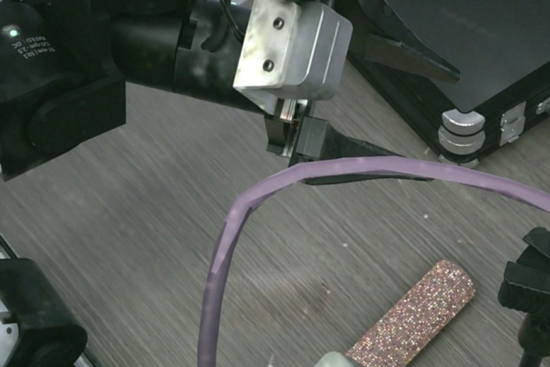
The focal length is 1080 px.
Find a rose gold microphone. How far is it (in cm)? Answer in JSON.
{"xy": [383, 354], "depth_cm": 80.8}
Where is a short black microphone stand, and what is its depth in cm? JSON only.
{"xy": [526, 287], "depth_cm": 51.8}
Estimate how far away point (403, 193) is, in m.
0.924
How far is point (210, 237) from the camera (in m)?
0.911
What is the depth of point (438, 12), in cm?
93.3
